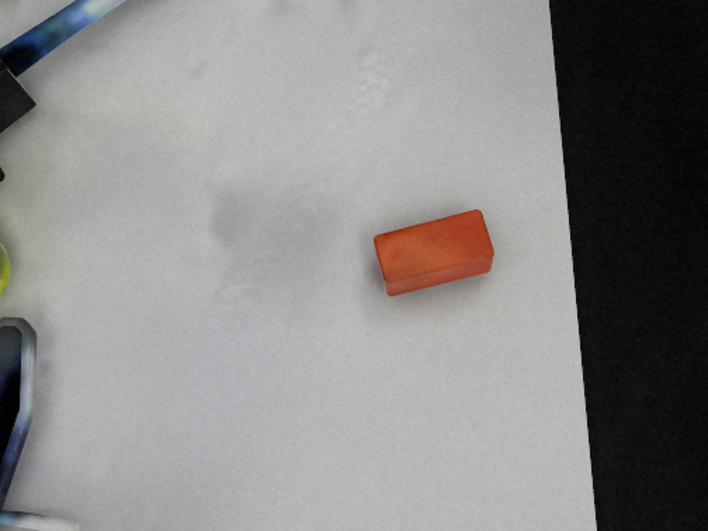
With the point at (x=257, y=434) as zero, what's the depth of the point at (x=634, y=454)? Answer: The point at (x=634, y=454) is farther by 698 mm.
What's farther from the viewpoint: the point at (x=299, y=80) or the point at (x=624, y=519)? Answer: The point at (x=624, y=519) is the farther one.
Depth reading at the orange block @ (x=444, y=247)? Answer: Roughly 451 mm.
Which of the point at (x=103, y=370) and the point at (x=554, y=17) is at the greater distance from the camera? Answer: The point at (x=554, y=17).
Estimate the distance from the camera to the point at (x=4, y=82). Answer: Roughly 507 mm from the viewpoint.
Determine the distance from the point at (x=257, y=434) to the point at (x=624, y=519). Answer: About 821 mm.
Using depth, how far is the point at (x=103, y=370) from the orange block @ (x=444, y=247)? Answer: Approximately 204 mm.
distance from the point at (x=634, y=454) to the point at (x=4, y=82)? Answer: Estimated: 943 mm.
